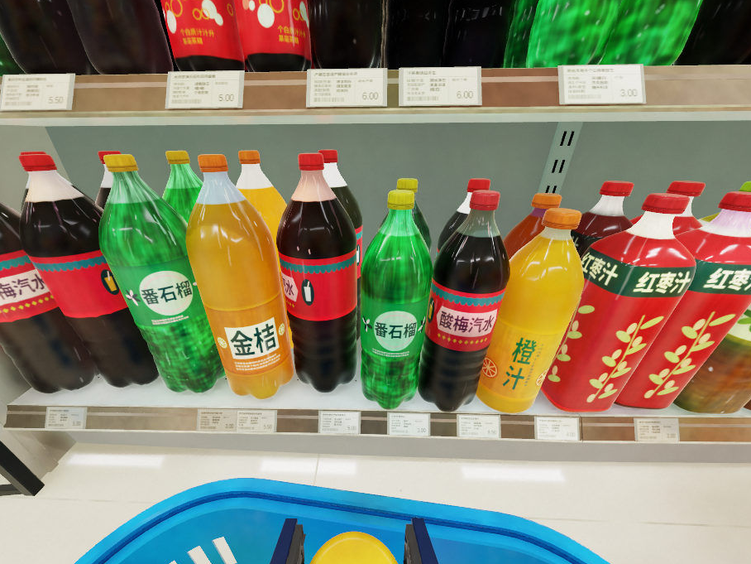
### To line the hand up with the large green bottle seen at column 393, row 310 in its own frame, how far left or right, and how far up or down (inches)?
It's 1.7 in to the right and 2.1 in up.

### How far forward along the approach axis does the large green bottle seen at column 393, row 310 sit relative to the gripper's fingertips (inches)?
Something like 10.1 in.

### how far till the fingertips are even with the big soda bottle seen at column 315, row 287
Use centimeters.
28.1 cm or so.

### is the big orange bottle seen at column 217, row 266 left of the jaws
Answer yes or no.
Yes.

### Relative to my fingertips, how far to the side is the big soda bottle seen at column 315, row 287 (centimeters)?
5.1 cm to the left, roughly.

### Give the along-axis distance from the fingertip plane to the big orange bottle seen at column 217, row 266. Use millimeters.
About 255 mm, forward only.

